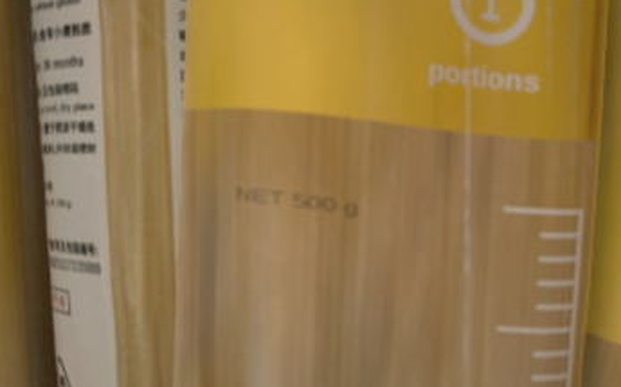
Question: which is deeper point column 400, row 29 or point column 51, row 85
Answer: point column 51, row 85

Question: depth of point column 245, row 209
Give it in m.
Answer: 0.137

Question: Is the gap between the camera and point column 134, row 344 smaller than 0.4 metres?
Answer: Yes

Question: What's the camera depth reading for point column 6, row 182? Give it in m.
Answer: 0.193

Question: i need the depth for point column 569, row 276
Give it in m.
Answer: 0.145

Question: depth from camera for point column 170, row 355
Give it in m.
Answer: 0.173

